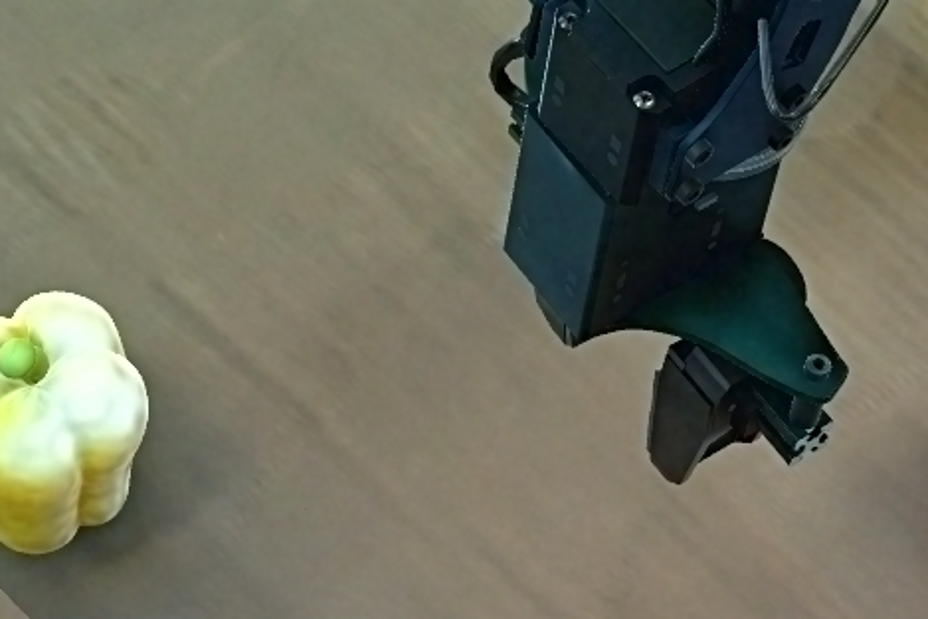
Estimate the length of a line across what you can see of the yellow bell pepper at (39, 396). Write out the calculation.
Actual size ≈ 5.5 cm
Endpoints: (8, 318), (90, 525)
Apparent size = √((90 - 8)² + (525 - 318)²) = 223 px
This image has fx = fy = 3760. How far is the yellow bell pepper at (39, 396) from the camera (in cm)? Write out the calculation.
Depth = focal length × actual size / apparent size = 3760 × 5.5 / 223 = 92.7 cm
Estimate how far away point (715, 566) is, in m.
0.93
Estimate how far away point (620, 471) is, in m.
0.94
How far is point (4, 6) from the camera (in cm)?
100.1
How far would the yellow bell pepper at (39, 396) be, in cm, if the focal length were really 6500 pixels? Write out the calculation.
Depth = focal length × actual size / apparent size = 6500 × 5.5 / 223 = 160.3 cm
